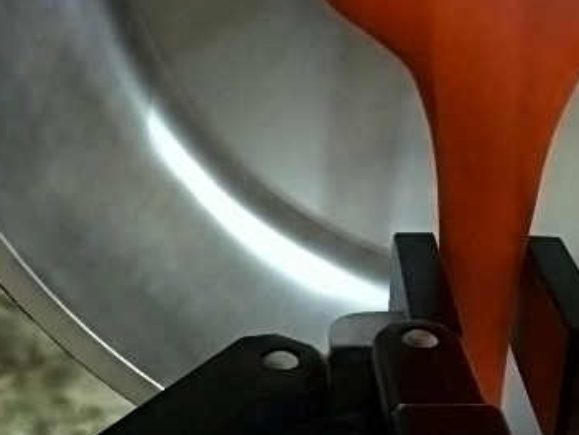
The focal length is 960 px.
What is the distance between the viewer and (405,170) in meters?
0.248

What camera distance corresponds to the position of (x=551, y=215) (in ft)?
0.842

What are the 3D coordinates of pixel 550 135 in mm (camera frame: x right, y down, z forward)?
(42, -13, 157)

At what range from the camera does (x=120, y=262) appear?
0.746 ft

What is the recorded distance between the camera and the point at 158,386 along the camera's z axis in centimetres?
22.3

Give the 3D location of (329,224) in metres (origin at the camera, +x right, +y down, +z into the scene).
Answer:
(0.011, 0.002, 0.256)

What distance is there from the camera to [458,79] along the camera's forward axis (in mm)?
150

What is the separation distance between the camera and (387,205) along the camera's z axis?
0.253 meters

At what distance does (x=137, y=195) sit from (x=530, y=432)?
0.401ft

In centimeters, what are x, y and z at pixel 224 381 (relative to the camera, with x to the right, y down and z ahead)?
(-0.8, 2.0, 11.6)

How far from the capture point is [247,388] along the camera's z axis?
11.5 centimetres

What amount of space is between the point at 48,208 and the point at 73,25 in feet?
0.138

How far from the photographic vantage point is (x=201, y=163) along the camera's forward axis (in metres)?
0.243

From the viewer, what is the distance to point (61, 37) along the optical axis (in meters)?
0.217
